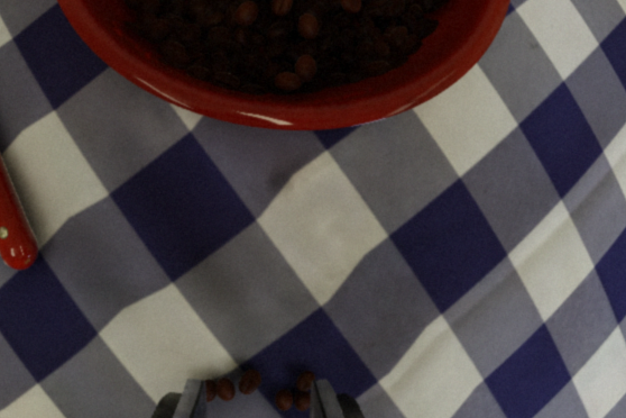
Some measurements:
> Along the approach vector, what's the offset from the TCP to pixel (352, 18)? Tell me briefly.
Something like 1.5 centimeters.
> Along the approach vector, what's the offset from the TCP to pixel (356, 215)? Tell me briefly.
Something like 2.5 centimeters.
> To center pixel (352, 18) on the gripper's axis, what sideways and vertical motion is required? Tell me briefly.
3.7 centimeters to the right and 14.4 centimeters up.
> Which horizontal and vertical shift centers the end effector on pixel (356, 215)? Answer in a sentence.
The offset is 3.9 centimeters to the right and 6.6 centimeters up.
